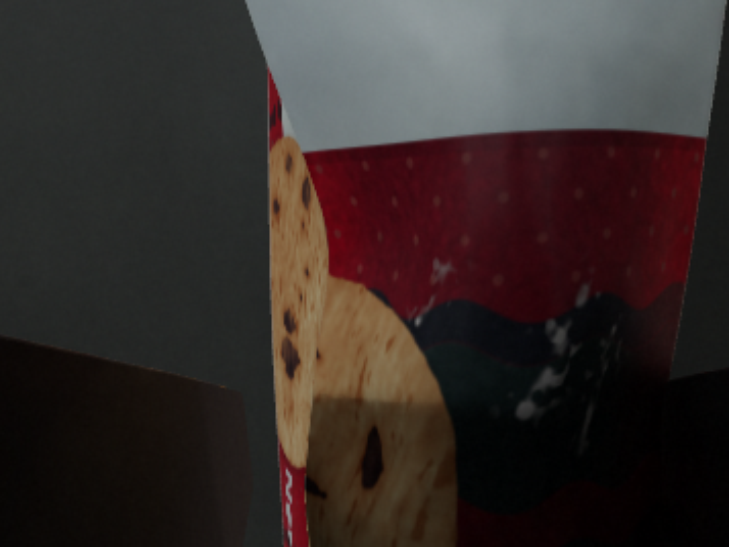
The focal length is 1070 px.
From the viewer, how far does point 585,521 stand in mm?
70

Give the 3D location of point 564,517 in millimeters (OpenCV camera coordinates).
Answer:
(13, 16, 69)

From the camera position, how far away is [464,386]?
6.8 centimetres

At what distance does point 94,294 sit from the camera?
267 mm

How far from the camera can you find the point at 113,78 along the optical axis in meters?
0.257

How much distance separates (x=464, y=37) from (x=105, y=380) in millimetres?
30

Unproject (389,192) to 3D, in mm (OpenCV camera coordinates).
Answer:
(2, -6, 74)

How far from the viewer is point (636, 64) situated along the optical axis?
0.224 feet

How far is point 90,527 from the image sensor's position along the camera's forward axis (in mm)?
55

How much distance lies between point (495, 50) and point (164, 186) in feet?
0.642

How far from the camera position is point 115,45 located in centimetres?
25.5

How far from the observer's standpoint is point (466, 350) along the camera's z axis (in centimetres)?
6.8

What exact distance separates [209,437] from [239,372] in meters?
0.172

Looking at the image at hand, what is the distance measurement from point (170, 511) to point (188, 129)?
18.8 cm

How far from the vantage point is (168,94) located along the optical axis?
250 mm

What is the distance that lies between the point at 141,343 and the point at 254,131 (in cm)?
6.1

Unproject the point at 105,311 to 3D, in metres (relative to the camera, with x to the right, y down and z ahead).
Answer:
(-0.064, 0.009, 0.267)
